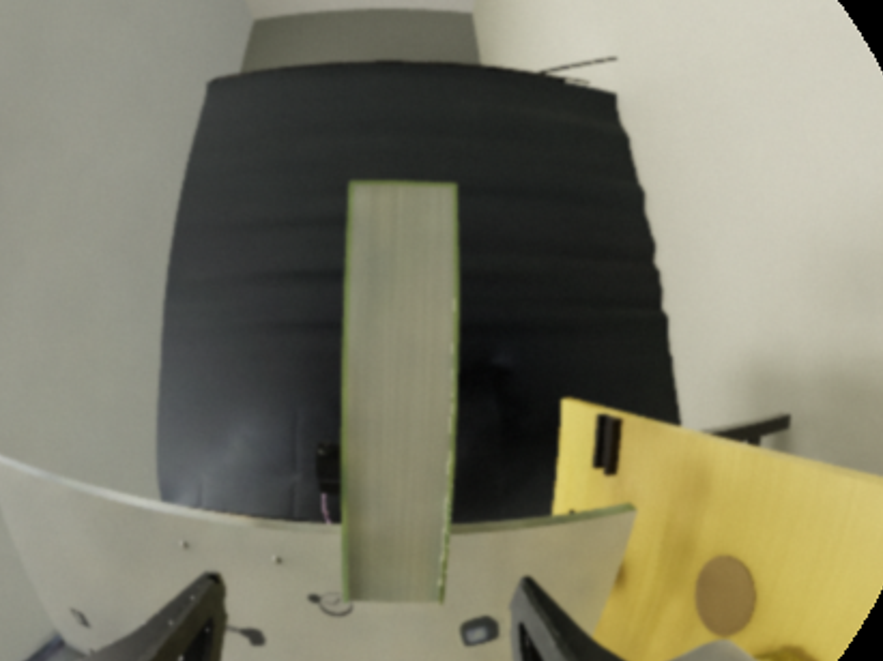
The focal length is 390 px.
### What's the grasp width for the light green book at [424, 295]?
1.6 in

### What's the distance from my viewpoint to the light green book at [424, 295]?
5.4 in

